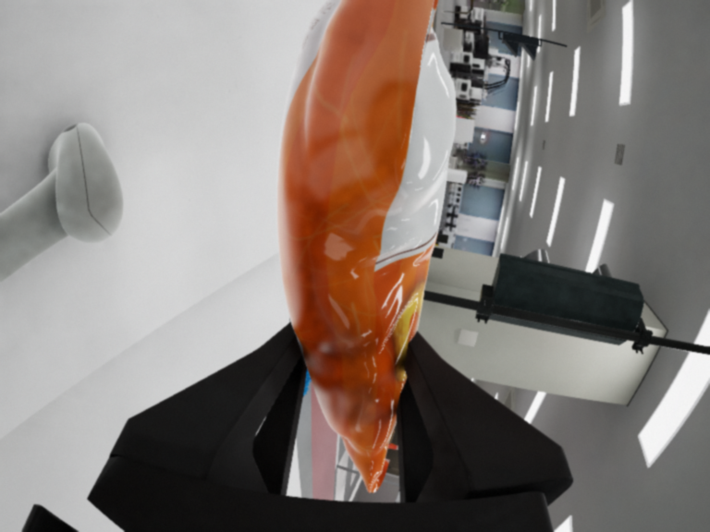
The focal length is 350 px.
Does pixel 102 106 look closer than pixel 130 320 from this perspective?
Yes

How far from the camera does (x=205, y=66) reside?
0.867 ft

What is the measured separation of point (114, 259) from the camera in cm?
22.5

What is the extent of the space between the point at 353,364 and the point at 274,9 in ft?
1.368

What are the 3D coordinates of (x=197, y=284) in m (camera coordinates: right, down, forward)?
(-0.161, 0.019, 0.329)

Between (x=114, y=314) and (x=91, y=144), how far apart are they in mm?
152

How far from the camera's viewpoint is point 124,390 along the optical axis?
0.966 feet

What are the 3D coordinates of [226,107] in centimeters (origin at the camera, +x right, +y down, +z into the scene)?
(-13.0, -16.0, 30.8)

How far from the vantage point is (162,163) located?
0.828ft

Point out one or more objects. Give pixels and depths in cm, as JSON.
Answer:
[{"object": "orange snack bag", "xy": [393, 175], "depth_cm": 3.8}, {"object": "grey barcode scanner", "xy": [34, 220], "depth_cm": 11.4}]

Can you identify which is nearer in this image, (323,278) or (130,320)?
(323,278)

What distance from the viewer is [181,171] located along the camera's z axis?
276 mm

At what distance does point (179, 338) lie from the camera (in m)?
0.375

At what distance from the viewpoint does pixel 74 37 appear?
13.8cm

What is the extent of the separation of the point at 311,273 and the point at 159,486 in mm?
43

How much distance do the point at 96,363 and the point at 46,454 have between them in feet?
0.407

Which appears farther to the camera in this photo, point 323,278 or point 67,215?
point 67,215

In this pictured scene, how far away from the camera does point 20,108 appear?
122 millimetres
